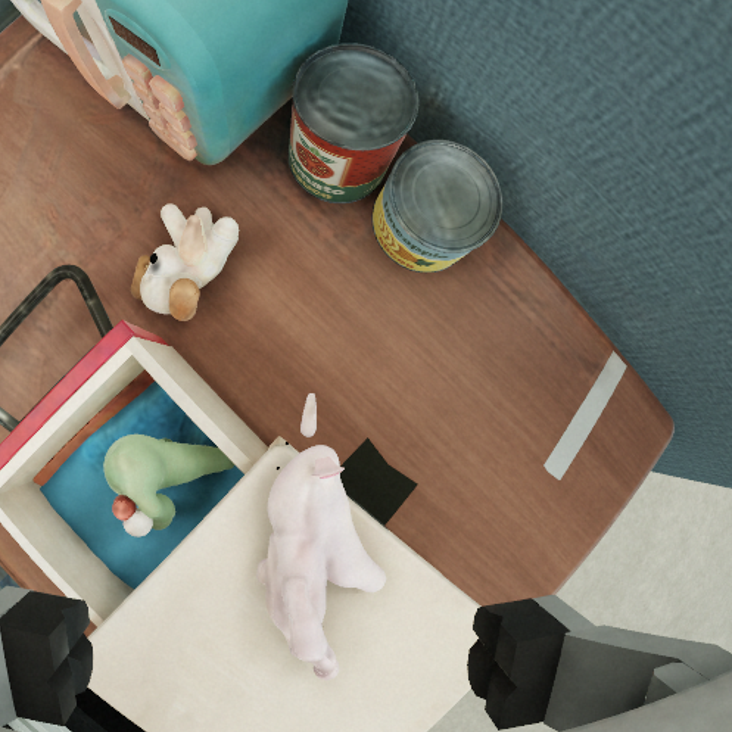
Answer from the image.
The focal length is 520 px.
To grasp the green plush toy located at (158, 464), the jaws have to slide left.
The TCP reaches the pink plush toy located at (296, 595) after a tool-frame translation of 0.3 inches to the right, 1.3 inches down and 3.6 inches forward.
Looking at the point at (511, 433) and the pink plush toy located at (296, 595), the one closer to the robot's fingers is the pink plush toy located at (296, 595).
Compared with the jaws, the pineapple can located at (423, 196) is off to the right.
